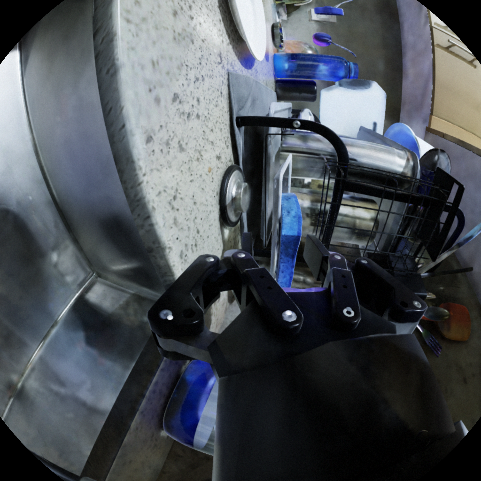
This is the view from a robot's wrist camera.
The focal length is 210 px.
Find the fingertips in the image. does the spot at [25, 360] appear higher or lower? lower
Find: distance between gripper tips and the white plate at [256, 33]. 392 millimeters
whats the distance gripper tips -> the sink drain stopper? 103 millimeters
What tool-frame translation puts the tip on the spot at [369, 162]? right by 149 millimeters, up by 75 millimeters, forward by 107 millimeters
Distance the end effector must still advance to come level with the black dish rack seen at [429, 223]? 50 millimeters
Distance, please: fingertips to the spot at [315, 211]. 176 millimeters
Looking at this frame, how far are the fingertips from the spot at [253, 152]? 243 millimeters
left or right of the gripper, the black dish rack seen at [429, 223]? right
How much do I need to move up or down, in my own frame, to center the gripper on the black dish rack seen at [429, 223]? up by 9 millimeters
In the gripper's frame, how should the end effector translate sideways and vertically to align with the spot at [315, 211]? right by 88 millimeters, down by 15 millimeters
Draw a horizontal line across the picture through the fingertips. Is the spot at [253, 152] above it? yes
